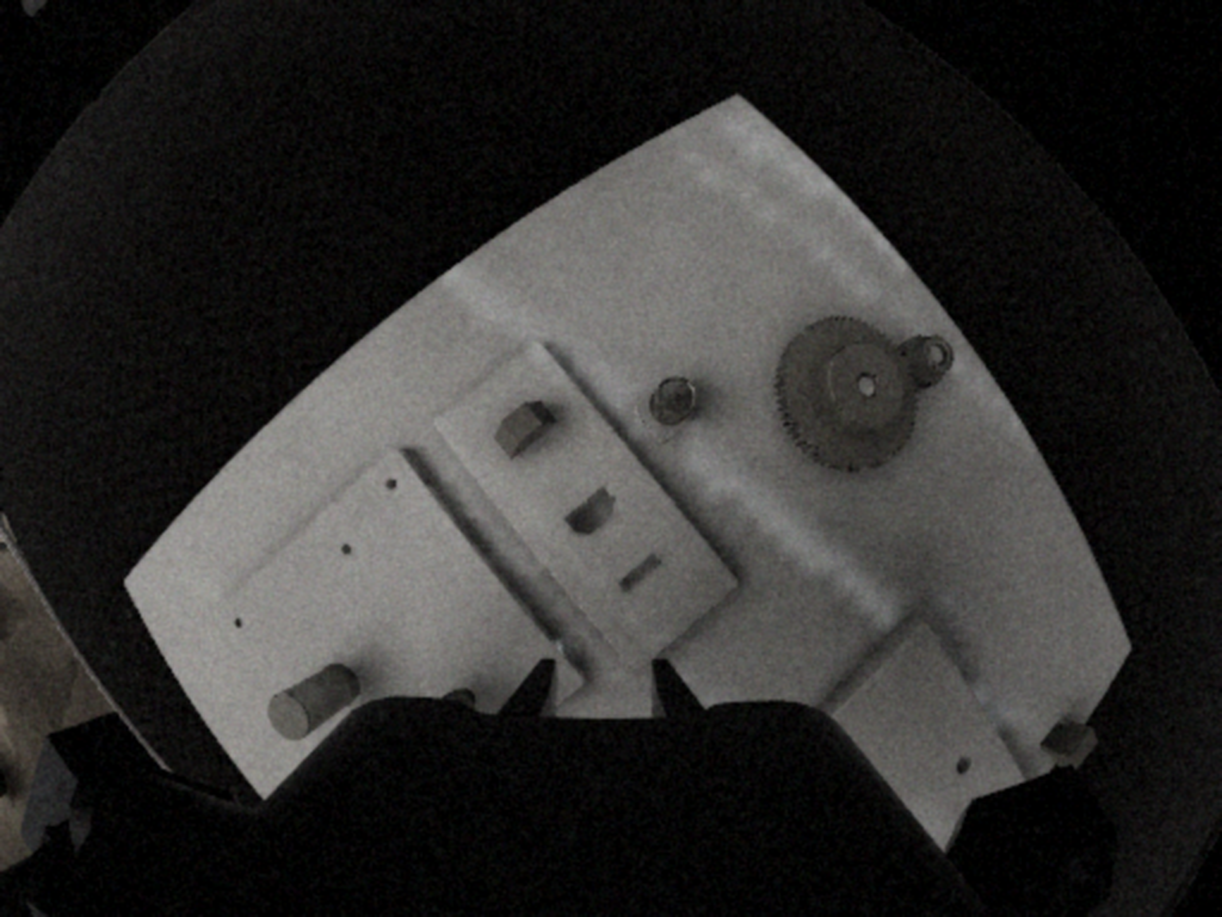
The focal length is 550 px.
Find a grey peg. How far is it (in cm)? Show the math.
Location: (526, 416)
Opposite edges: (499, 446), (546, 408)
Span in pixels = sqrt((546 - 499)^2 + (446 - 408)^2) = 60 px
Real span: about 2.1 cm
Depth = focal length * real span / span in pixels = 550 * 2.1 / 60 = 19.2 cm
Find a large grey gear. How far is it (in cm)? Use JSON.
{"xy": [807, 380], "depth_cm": 19.9}
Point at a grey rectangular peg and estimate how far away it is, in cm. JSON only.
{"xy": [1075, 753], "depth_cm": 17.1}
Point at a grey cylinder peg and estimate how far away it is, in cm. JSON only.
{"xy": [309, 703], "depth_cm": 14.2}
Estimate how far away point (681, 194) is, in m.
0.218
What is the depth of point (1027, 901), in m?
0.046
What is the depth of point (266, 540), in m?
0.190
